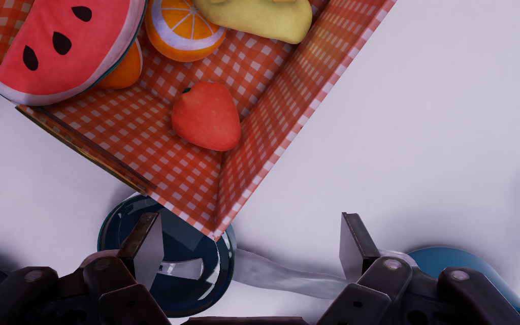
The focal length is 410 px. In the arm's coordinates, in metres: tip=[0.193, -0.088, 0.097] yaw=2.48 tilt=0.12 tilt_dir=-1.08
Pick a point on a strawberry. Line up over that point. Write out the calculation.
Strawberry: pixel (204, 120)
Going straight down, the gripper lands at: (275, 146)
Gap right in the picture ≈ -0.043 m
Gap up in the picture ≈ 0.030 m
Picture right, in the arm's axes = (cos(yaw), sin(yaw)) = (cos(2.48), sin(2.48)) = (-0.789, 0.614)
Picture up, in the arm's axes = (-sin(yaw), cos(yaw)) = (-0.614, -0.789)
Move = gap right × picture right + gap up × picture up = -0.043 × (-0.789, 0.614) + 0.030 × (-0.614, -0.789) = (0.016, -0.050) m
Goal = tip + move = (0.193, -0.088) + (0.016, -0.050) = (0.209, -0.138) m
Length of the move = √(0.016² + (-0.050)²) = 0.052 m
Lined up to begin with (within 0.02 m)? 0.052 ≥ 0.02, so no
